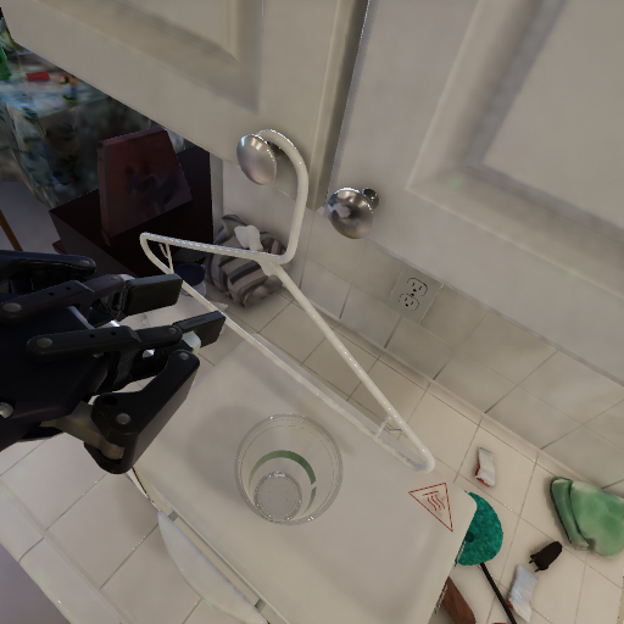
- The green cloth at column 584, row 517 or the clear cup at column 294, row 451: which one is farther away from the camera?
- The green cloth.
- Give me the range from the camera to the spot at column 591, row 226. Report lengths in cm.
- 19.3cm.
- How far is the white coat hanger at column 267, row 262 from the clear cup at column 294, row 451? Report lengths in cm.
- 19.8cm.
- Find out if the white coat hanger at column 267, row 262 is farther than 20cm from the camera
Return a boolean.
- True
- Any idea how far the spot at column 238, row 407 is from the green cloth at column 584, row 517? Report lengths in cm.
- 59.5cm.
